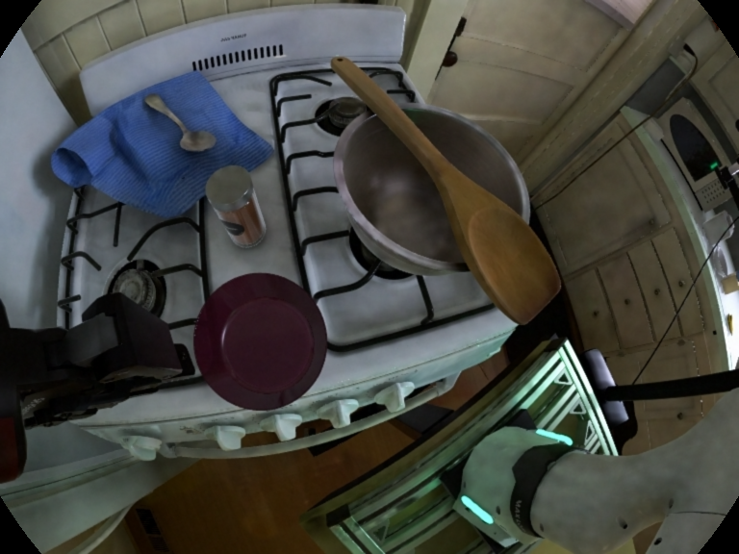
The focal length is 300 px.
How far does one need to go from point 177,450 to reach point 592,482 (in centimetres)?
55.3

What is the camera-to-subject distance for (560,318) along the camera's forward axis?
1405mm

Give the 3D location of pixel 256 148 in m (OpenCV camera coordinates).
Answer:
(-0.150, -0.170, 0.347)

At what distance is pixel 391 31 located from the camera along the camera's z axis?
1.343 feet

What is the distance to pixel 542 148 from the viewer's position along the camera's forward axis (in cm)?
124.9

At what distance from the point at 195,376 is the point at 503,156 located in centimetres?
38.5

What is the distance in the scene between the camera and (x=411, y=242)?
307mm

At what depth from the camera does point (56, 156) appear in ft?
0.712

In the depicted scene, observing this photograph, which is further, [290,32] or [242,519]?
[242,519]

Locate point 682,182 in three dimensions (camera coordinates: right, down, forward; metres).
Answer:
(1.370, -0.414, 0.719)

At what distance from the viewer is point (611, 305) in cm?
115.9

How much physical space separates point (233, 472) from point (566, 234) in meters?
2.023

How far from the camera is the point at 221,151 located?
1.082 ft

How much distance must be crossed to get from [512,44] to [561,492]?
1096mm

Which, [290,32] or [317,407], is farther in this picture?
[290,32]

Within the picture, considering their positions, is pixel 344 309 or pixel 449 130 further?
pixel 344 309

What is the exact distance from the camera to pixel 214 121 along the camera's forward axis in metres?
0.336
